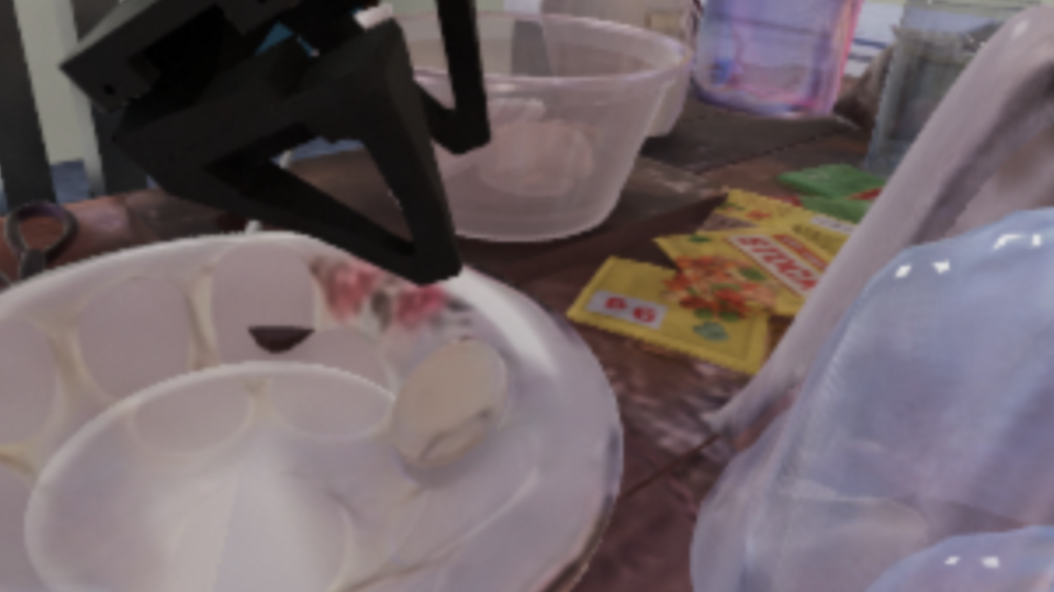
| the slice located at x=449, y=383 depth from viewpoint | 0.25 m. |
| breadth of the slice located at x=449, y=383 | 0.04 m. |
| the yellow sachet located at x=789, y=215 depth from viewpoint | 0.43 m. |
